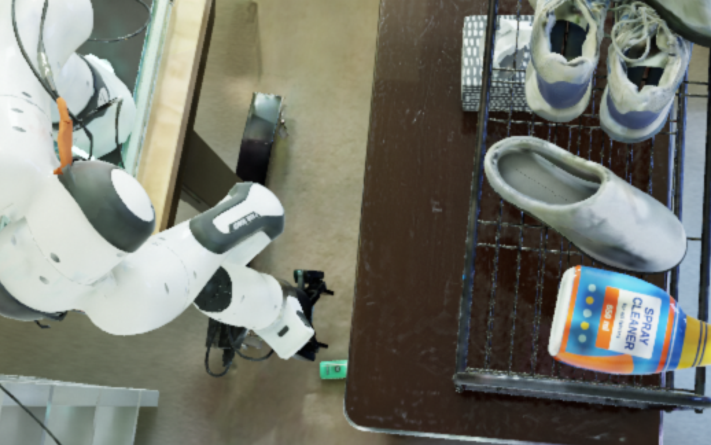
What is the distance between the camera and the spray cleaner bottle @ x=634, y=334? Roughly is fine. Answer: 43 inches
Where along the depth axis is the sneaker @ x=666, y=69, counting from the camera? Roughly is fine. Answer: 45 inches
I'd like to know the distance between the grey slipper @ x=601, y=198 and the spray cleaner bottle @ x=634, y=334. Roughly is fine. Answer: 6 inches
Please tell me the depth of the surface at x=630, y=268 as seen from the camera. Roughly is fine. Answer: 44 inches
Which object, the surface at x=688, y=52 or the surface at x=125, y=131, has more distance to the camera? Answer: the surface at x=125, y=131
